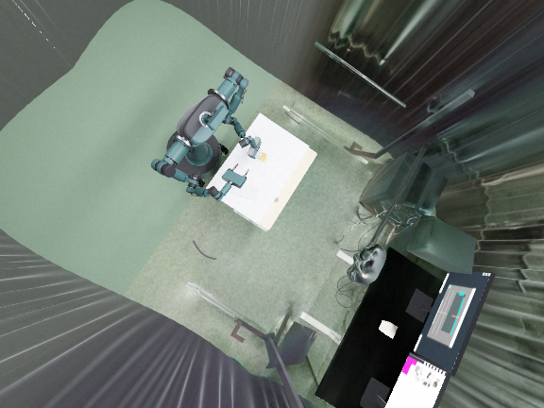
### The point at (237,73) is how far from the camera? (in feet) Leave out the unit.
6

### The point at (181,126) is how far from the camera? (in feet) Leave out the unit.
6

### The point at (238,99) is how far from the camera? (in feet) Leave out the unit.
7

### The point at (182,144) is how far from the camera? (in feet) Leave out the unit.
6

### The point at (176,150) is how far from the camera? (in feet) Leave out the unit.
6

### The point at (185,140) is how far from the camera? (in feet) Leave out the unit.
6

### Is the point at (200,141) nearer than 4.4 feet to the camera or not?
No

